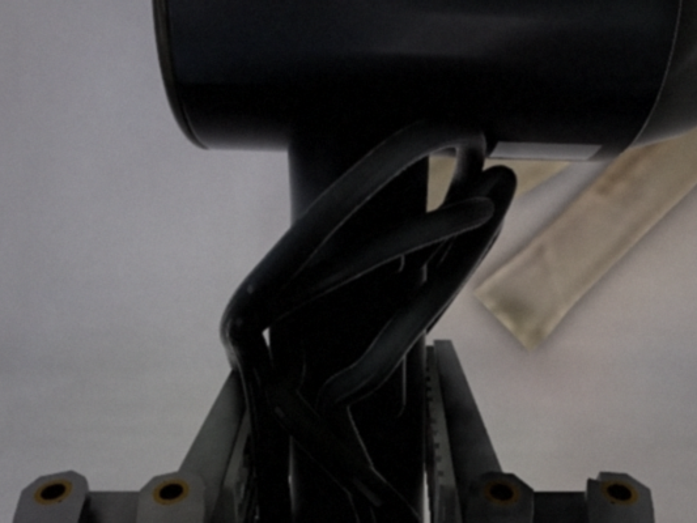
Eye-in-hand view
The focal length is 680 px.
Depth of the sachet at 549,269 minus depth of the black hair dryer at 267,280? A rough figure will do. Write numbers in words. Ten inches
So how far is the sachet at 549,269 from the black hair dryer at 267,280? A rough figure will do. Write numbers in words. Eleven inches
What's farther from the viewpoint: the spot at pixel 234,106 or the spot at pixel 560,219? The spot at pixel 560,219
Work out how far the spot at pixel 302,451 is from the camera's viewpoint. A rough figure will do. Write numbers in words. Six inches
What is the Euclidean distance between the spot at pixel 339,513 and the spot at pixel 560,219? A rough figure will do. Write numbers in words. Eleven inches
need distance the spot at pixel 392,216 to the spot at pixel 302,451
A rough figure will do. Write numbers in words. Two inches
